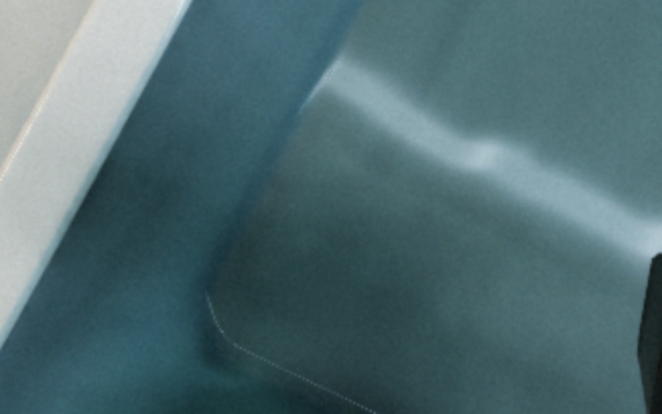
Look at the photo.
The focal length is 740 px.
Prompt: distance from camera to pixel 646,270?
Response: 23.2 cm

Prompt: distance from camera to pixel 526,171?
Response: 22.9 cm

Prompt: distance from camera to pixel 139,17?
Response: 13.5 cm

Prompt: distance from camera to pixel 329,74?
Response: 22.6 cm

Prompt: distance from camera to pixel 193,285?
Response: 22.2 cm

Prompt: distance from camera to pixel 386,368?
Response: 23.2 cm

